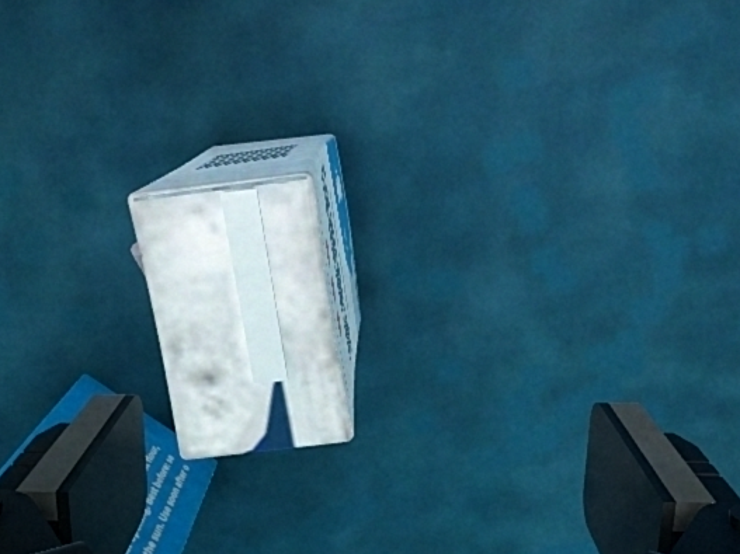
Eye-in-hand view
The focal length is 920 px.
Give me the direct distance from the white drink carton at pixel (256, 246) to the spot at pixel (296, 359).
28 millimetres.
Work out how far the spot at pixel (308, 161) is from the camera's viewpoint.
218 millimetres.
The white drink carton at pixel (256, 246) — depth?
201 millimetres.
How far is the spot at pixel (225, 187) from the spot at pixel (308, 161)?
26 millimetres.
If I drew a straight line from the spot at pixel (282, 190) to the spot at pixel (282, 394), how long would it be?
47 millimetres.
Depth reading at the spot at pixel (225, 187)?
199 millimetres.
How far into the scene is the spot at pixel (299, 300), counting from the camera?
206 millimetres.
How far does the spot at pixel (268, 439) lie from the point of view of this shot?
214 millimetres.
